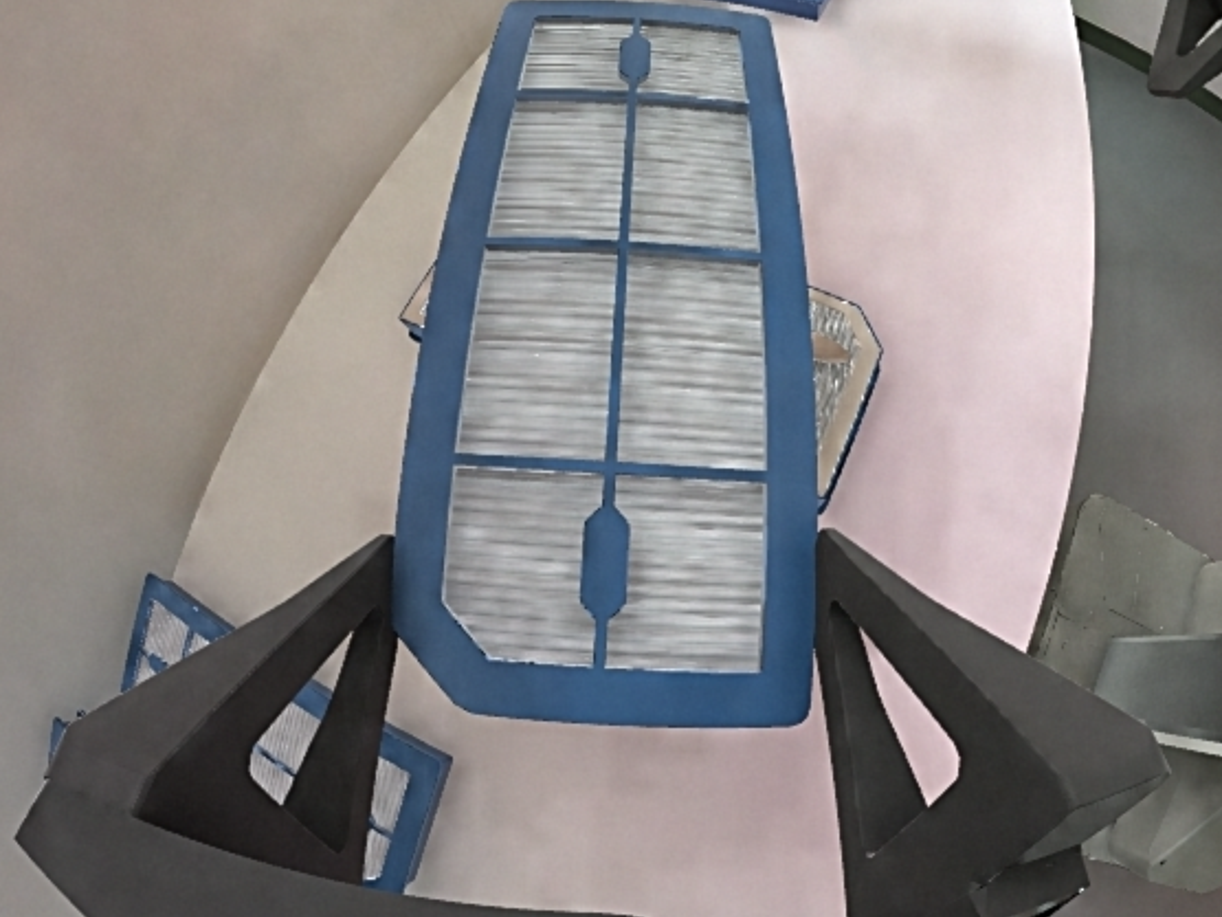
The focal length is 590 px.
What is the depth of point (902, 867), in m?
0.068
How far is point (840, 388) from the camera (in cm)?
21.3
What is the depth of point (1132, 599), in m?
0.615
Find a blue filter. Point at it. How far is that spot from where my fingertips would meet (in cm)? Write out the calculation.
Where the fingertips would meet: pixel (604, 556), depth ~ 11.7 cm
Blue filter: pixel (572, 341), depth ~ 12.7 cm
Ahead = object depth - fingertip depth = 12.7 - 11.7 = 1.0 cm
Right of the fingertips ~ -0.7 cm
Down from the fingertips ~ -4.6 cm
Distance = sqrt(ahead**2 + right**2 + down**2) = sqrt(1.0**2 + (-0.7)**2 + (-4.6)**2) = 4.8 cm
